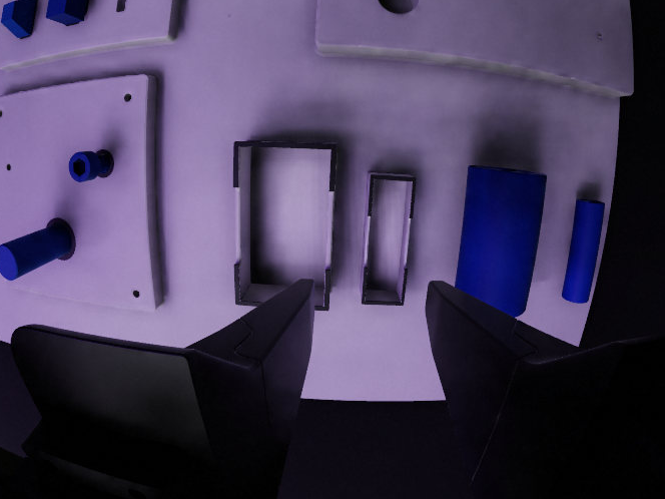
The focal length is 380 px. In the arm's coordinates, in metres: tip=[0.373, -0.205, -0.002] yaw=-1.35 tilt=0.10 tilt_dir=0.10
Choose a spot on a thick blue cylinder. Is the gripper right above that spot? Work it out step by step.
Thick blue cylinder: pixel (512, 203)
Where the gripper would land: (360, 244)
Offset right in the image ≈ 0.054 m
Offset up in the image ≈ 0.025 m
Image right, in the arm's axes = (cos(yaw), sin(yaw)) = (cos(-1.35), sin(-1.35)) = (0.219, -0.976)
Image up, in the arm's axes = (-sin(yaw), cos(yaw)) = (0.976, 0.219)
Move = offset right × image right + offset up × image up = 0.054 × (0.219, -0.976) + 0.025 × (0.976, 0.219) = (0.036, -0.047) m
New position = tip + move = (0.373, -0.205) + (0.036, -0.047) = (0.409, -0.252) m
Length of the move = √(0.036² + (-0.047)²) = 0.059 m
Lined up (within 0.02 m)? 0.059 ≥ 0.02, so no
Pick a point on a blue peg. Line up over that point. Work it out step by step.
Blue peg: pixel (14, 264)
Where the gripper would land: (360, 244)
Offset right in the image ≈ -0.143 m
Offset up in the image ≈ 0.000 m
Image right, in the arm's axes = (cos(yaw), sin(yaw)) = (cos(-1.35), sin(-1.35)) = (0.219, -0.976)
Image up, in the arm's axes = (-sin(yaw), cos(yaw)) = (0.976, 0.219)
Move = offset right × image right + offset up × image up = -0.143 × (0.219, -0.976) + 0.000 × (0.976, 0.219) = (-0.031, 0.140) m
New position = tip + move = (0.373, -0.205) + (-0.031, 0.140) = (0.342, -0.065) m
Length of the move = √((-0.031)² + 0.140²) = 0.143 m
Already lined up (within 0.02 m)? 0.143 ≥ 0.02, so no
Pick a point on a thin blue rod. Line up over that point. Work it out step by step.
Thin blue rod: pixel (582, 254)
Where the gripper would land: (360, 244)
Offset right in the image ≈ 0.106 m
Offset up in the image ≈ 0.000 m
Image right, in the arm's axes = (cos(yaw), sin(yaw)) = (cos(-1.35), sin(-1.35)) = (0.219, -0.976)
Image up, in the arm's axes = (-sin(yaw), cos(yaw)) = (0.976, 0.219)
Move = offset right × image right + offset up × image up = 0.106 × (0.219, -0.976) + 0.000 × (0.976, 0.219) = (0.023, -0.103) m
New position = tip + move = (0.373, -0.205) + (0.023, -0.103) = (0.396, -0.308) m
Length of the move = √(0.023² + (-0.103)²) = 0.106 m
Already lined up (within 0.02 m)? 0.106 ≥ 0.02, so no
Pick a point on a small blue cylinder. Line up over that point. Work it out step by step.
Small blue cylinder: pixel (88, 170)
Where the gripper would land: (360, 244)
Offset right in the image ≈ -0.112 m
Offset up in the image ≈ 0.035 m
Image right, in the arm's axes = (cos(yaw), sin(yaw)) = (cos(-1.35), sin(-1.35)) = (0.219, -0.976)
Image up, in the arm's axes = (-sin(yaw), cos(yaw)) = (0.976, 0.219)
Move = offset right × image right + offset up × image up = -0.112 × (0.219, -0.976) + 0.035 × (0.976, 0.219) = (0.010, 0.117) m
New position = tip + move = (0.373, -0.205) + (0.010, 0.117) = (0.383, -0.088) m
Length of the move = √(0.010² + 0.117²) = 0.117 m
Already lined up (within 0.02 m)? 0.117 ≥ 0.02, so no
